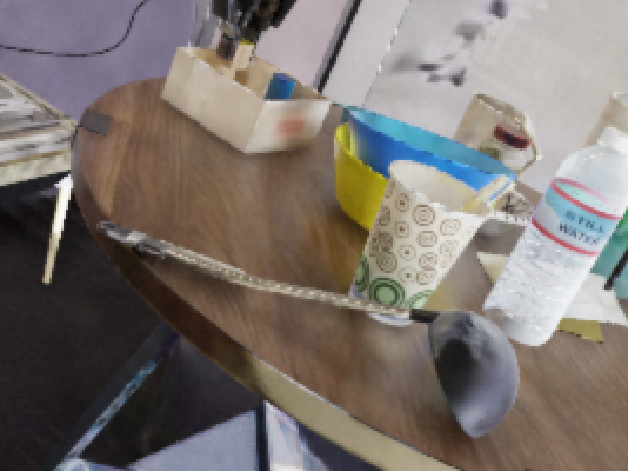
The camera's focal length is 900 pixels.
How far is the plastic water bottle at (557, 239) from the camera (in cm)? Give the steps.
True span ≈ 6.1 cm
Edge pixels: (529, 223), (594, 260)
Span in the image = sqrt((594 - 529)^2 + (260 - 223)^2) = 75 px
Depth = focal length * true span / span in the image = 900 * 6.1 / 75 = 73.2 cm
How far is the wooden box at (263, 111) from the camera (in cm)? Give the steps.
True span ≈ 18.7 cm
Edge pixels: (174, 59), (315, 142)
Span in the image = sqrt((315 - 174)^2 + (142 - 59)^2) = 164 px
Depth = focal length * true span / span in the image = 900 * 18.7 / 164 = 102.6 cm
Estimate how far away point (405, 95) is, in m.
2.683
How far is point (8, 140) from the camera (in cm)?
127.2
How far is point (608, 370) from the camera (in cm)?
80.1
